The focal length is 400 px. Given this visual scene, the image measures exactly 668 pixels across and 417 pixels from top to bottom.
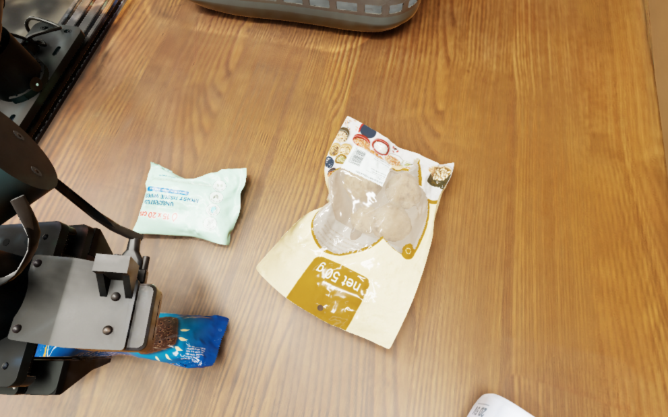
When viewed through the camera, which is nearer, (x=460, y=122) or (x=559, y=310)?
(x=559, y=310)

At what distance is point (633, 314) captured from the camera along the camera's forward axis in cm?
39.3

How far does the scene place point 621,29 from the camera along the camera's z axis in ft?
1.781

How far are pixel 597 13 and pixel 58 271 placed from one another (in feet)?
2.270

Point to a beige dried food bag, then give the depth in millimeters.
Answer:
(371, 279), 393 millimeters

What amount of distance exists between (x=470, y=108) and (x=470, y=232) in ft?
0.548

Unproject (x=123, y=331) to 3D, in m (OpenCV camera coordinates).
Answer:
(-0.124, 0.073, 0.239)

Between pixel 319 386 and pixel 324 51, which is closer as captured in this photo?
pixel 319 386

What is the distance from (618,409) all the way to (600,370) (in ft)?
0.111

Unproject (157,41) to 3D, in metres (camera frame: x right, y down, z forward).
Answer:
(-0.250, -0.237, 0.570)

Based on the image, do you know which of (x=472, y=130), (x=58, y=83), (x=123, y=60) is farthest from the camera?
(x=123, y=60)

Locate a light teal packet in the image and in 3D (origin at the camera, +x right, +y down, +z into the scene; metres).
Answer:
(196, 207), at (-0.147, -0.002, 0.431)

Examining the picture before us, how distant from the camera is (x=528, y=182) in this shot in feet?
1.496

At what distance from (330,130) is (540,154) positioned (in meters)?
0.250

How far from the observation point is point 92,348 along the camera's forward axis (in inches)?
9.13

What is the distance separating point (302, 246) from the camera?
0.414 meters

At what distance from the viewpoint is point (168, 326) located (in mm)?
379

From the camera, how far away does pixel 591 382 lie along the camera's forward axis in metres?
0.371

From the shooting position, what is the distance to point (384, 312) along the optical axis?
381 mm
